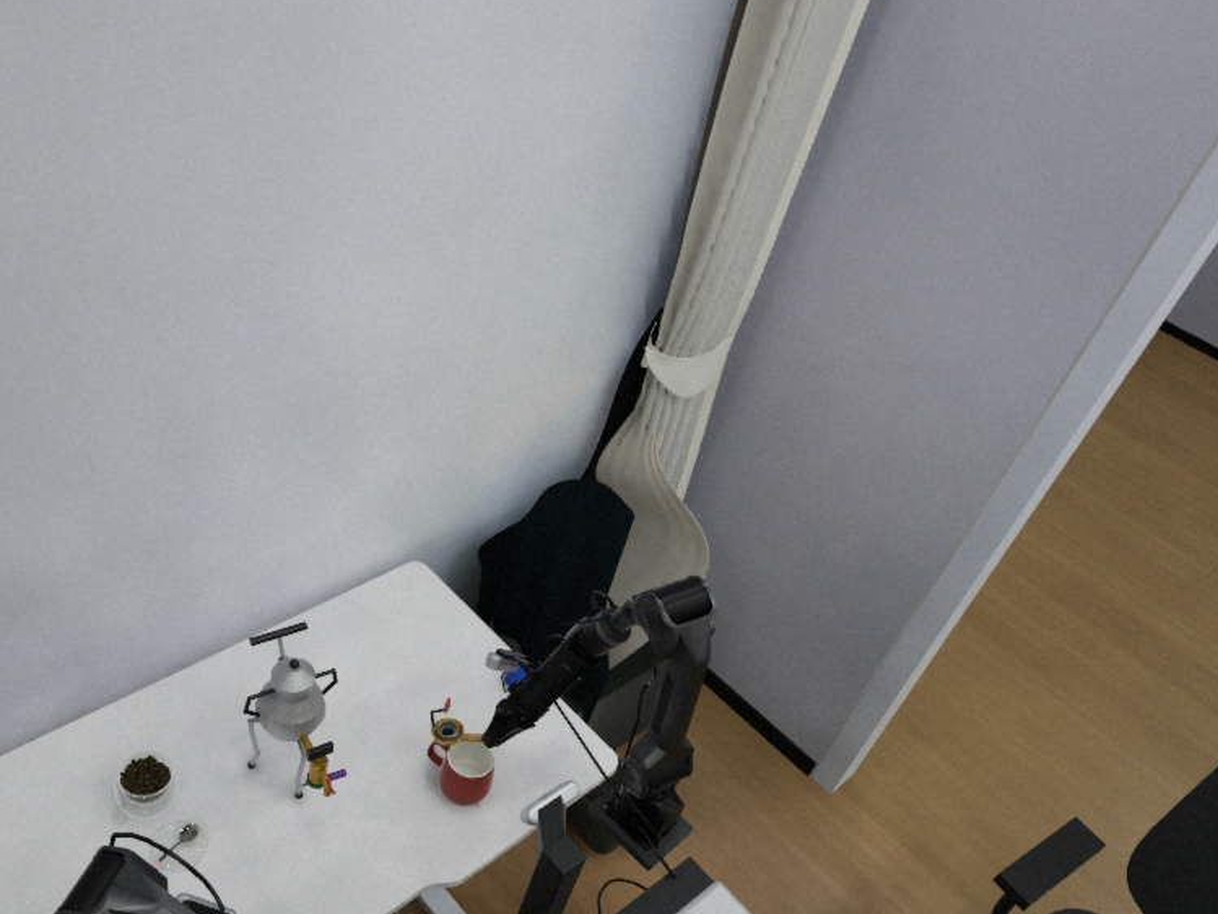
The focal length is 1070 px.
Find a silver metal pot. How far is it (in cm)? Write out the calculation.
Pixel: (282, 698)
Edges: (245, 704), (325, 712)
Apparent size = √((325 - 245)² + (712 - 704)²) = 80 px
Physical size ≈ 12.6 cm
Depth = focal length · physical size / apparent size = 1070 · 12.6 / 80 = 168.5 cm
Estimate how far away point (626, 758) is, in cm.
158.6
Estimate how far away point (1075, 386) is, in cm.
207.1
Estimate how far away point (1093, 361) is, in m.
2.03
